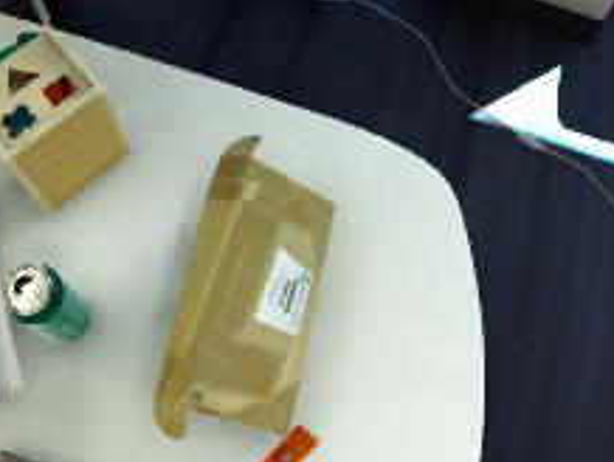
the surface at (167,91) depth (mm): 770
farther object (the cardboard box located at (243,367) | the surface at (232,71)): surface at (232,71)
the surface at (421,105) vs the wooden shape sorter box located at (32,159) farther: surface at (421,105)
